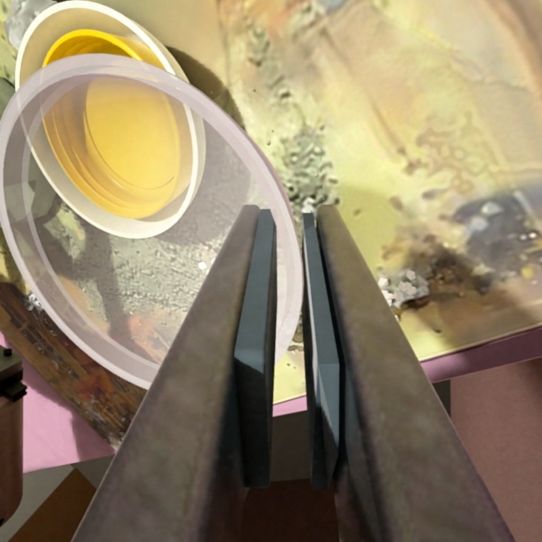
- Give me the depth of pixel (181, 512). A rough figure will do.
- In camera coordinates, pixel (181, 512) has a depth of 2 centimetres.
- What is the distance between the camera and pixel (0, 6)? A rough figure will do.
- In camera coordinates, pixel (0, 6) has a depth of 16 centimetres.
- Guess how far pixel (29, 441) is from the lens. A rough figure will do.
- The distance between the lens and pixel (29, 441) is 39 centimetres.
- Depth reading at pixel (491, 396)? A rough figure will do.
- The z-distance from the camera to pixel (491, 396) is 47 centimetres.
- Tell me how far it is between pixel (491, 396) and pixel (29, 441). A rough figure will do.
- Between pixel (491, 396) and pixel (29, 441), the distance is 54 centimetres.
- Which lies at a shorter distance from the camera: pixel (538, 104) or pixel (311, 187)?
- Of pixel (538, 104) and pixel (311, 187), the one in front from the camera's view is pixel (538, 104).
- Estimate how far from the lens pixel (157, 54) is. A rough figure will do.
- Pixel (157, 54) sits 12 centimetres from the camera.
